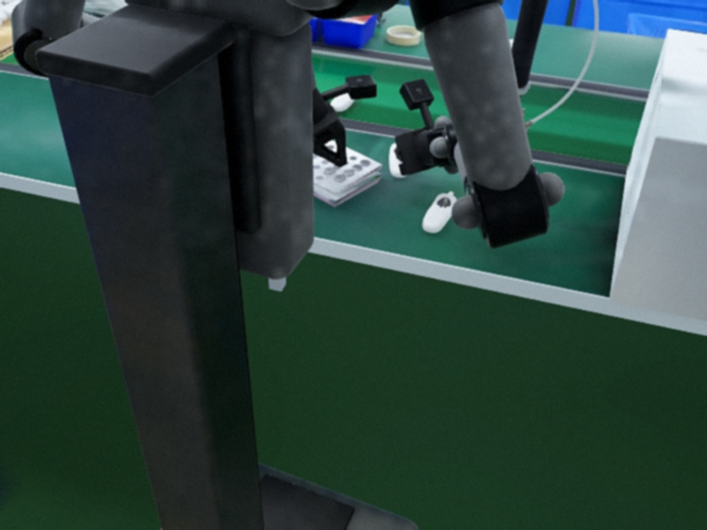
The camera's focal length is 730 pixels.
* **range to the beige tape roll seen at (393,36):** 174.8 centimetres
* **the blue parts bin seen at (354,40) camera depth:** 171.1 centimetres
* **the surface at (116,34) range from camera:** 59.6 centimetres
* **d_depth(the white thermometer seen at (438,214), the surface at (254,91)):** 47.4 centimetres
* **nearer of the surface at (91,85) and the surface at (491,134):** The surface at (91,85)
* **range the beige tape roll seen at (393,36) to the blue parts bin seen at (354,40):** 10.4 centimetres
